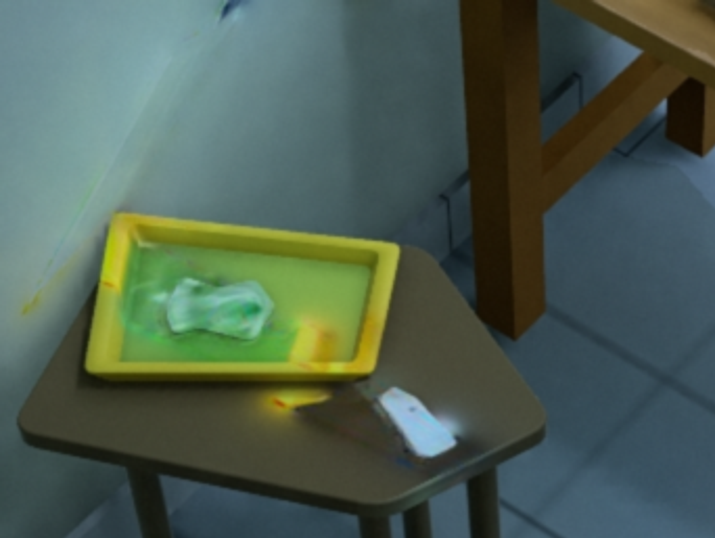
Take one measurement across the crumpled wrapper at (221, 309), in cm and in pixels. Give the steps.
Actual span: about 11.5 cm
Edges: (167, 308), (273, 311)
Apparent span = sqrt((273 - 167)^2 + (311 - 308)^2) = 106 px
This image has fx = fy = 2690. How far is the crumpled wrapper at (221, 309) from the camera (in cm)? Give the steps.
Distance = focal length * actual span / apparent span = 2690 * 11.5 / 106 = 291.8 cm
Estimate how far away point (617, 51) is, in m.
3.77
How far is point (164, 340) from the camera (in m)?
2.90
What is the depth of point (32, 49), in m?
2.72
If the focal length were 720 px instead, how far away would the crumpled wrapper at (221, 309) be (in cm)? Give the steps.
Distance = focal length * actual span / apparent span = 720 * 11.5 / 106 = 78.1 cm
